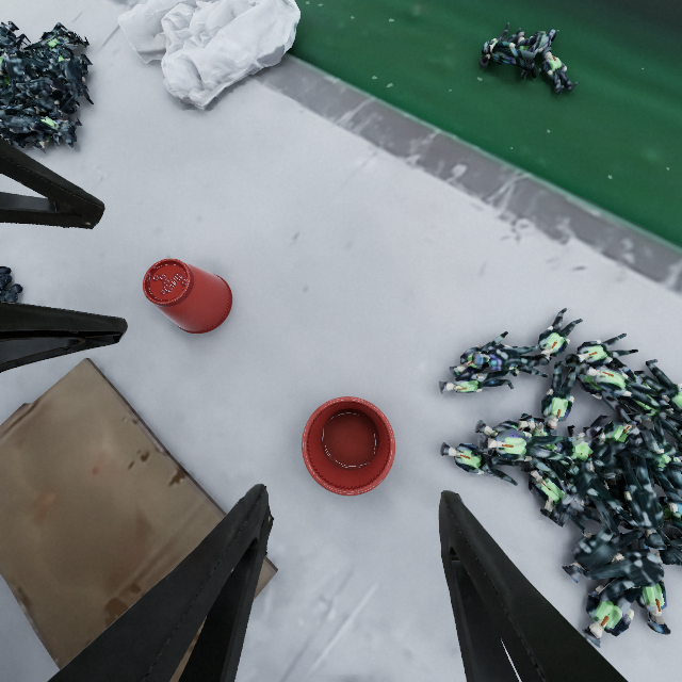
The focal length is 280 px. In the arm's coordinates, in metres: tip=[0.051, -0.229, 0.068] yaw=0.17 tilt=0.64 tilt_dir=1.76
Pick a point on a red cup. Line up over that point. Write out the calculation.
Red cup: pixel (334, 453)
Spot straight below the gripper: (354, 477)
Offset right in the picture: about -0.010 m
Offset up in the picture: about 0.009 m
Picture right, in the arm's axes = (cos(yaw), sin(yaw)) = (cos(0.17), sin(0.17)) = (0.986, 0.169)
Picture up, in the arm's axes = (-sin(yaw), cos(yaw)) = (-0.169, 0.986)
Move = offset right * picture right + offset up * picture up = -0.010 * (0.986, 0.169) + 0.009 * (-0.169, 0.986) = (-0.011, 0.007) m
New position = tip + move = (0.051, -0.229) + (-0.011, 0.007) = (0.040, -0.222) m
Distance to move = sqrt((-0.011)^2 + 0.007^2) = 0.013 m
Lined up before moving (within 0.02 m)? 0.013 < 0.02, so yes
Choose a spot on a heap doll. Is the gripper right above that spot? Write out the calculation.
Heap doll: pixel (494, 356)
Spot straight below the gripper: (354, 477)
Offset right in the picture: about 0.065 m
Offset up in the picture: about 0.054 m
Picture right, in the arm's axes = (cos(yaw), sin(yaw)) = (cos(0.17), sin(0.17)) = (0.986, 0.169)
Picture up, in the arm's axes = (-sin(yaw), cos(yaw)) = (-0.169, 0.986)
Move = offset right * picture right + offset up * picture up = 0.065 * (0.986, 0.169) + 0.054 * (-0.169, 0.986) = (0.055, 0.064) m
New position = tip + move = (0.051, -0.229) + (0.055, 0.064) = (0.106, -0.165) m
Distance to move = sqrt(0.055^2 + 0.064^2) = 0.084 m
Lined up (within 0.02 m)? 0.084 >= 0.02, so no
